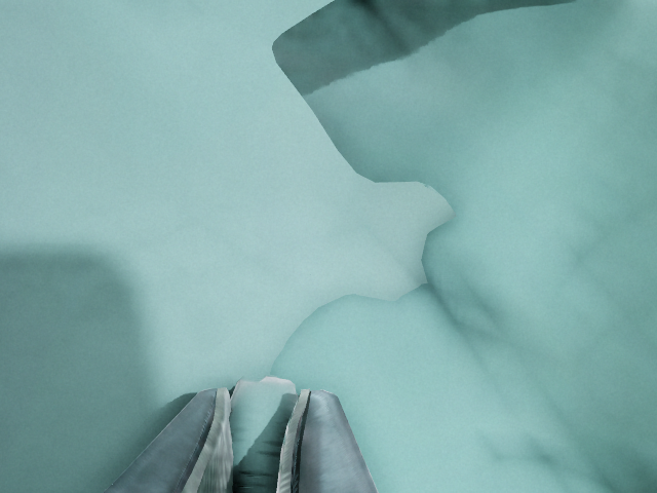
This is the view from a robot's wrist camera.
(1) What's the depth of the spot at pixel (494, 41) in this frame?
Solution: Around 6.6 inches
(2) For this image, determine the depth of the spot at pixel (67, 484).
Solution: Around 4.6 inches
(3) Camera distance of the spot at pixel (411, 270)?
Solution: Around 5.5 inches
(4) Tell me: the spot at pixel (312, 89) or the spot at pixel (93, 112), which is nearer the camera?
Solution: The spot at pixel (93, 112)
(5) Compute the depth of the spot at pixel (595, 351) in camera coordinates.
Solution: Around 4.6 inches
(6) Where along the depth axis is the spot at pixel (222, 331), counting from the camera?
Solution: Around 4.9 inches
